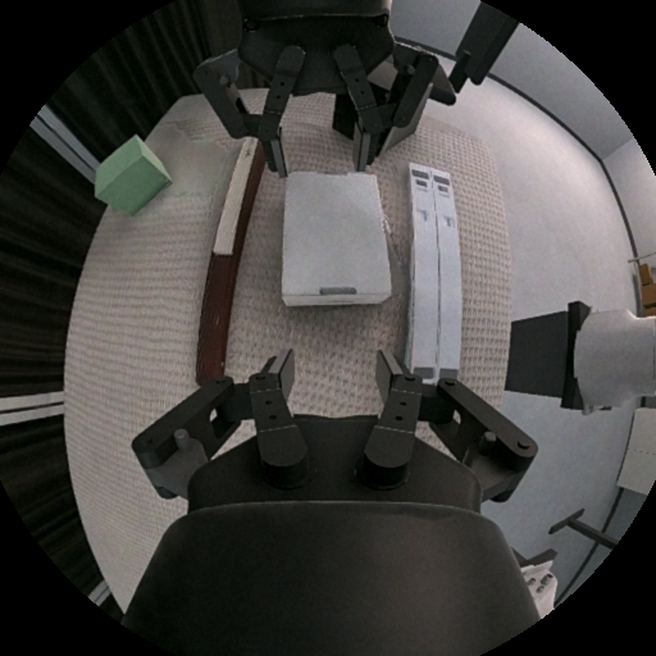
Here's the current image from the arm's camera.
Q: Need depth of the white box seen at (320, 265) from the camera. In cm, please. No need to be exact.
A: 20
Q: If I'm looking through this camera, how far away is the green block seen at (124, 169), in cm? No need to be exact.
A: 17
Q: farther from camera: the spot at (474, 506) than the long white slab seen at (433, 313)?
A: nope
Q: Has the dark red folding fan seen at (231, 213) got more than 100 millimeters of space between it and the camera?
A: yep
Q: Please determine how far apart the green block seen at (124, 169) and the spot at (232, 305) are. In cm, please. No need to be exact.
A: 21
